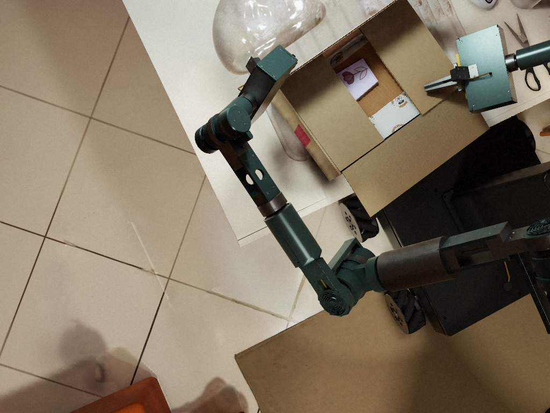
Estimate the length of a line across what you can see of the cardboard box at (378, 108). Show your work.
Real size ~ 35.8 cm
Endpoints: (312, 157), (448, 58)
Apparent size = sqrt((448 - 312)**2 + (157 - 58)**2) = 168 px
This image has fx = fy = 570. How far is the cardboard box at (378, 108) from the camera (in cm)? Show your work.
Depth = focal length * real size / apparent size = 570 * 35.8 / 168 = 121.5 cm
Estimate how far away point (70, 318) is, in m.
1.95
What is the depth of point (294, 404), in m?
1.99
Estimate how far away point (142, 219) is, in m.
2.00
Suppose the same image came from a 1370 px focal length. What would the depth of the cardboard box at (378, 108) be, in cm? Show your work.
Depth = focal length * real size / apparent size = 1370 * 35.8 / 168 = 291.9 cm
